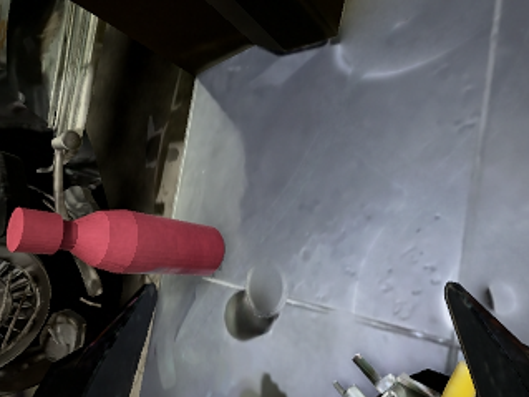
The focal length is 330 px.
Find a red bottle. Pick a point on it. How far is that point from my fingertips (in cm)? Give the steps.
Where the fingertips would meet: pixel (300, 263), depth ≈ 12.5 cm
Red bottle: pixel (135, 241), depth ≈ 33.4 cm
Forward = object depth - fingertip depth = 33.4 - 12.5 = 20.9 cm
Right of the fingertips ≈ -16.0 cm
Down from the fingertips ≈ -0.3 cm
Total distance = √(forward² + right² + down²) = √(20.9² + (-16.0)² + (-0.3)²) = 26.3 cm
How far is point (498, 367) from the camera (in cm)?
8.6
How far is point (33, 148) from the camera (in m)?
0.605
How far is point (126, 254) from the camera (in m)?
0.332
